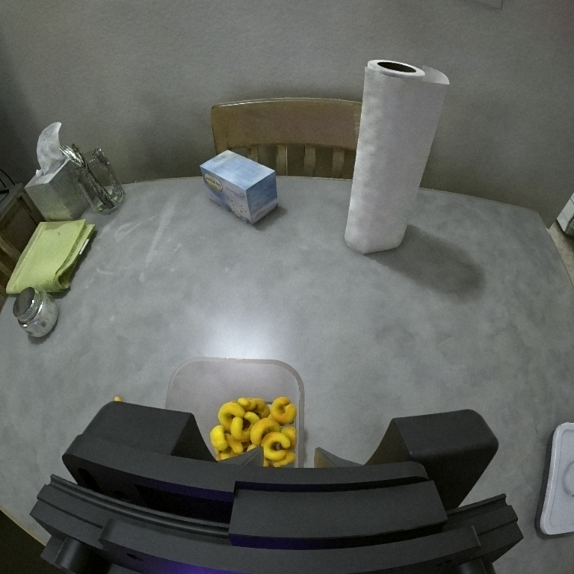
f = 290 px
- What depth would a depth sensor at the camera report for the white paper towel roll at (388, 116)?
- 26.3cm
- What's the distance from my viewpoint to the yellow green cloth at (53, 261)?
- 45.0cm
- Taking depth into account, what's the distance between the clear glass jar at (105, 178) and the silver round jar at (29, 299)?
- 28.1cm
- Where along the depth axis is the clear glass jar at (105, 178), counting from the camera?
- 49.1cm
- What's the distance to the silver round jar at (29, 299) from the camera position?
- 36.2cm
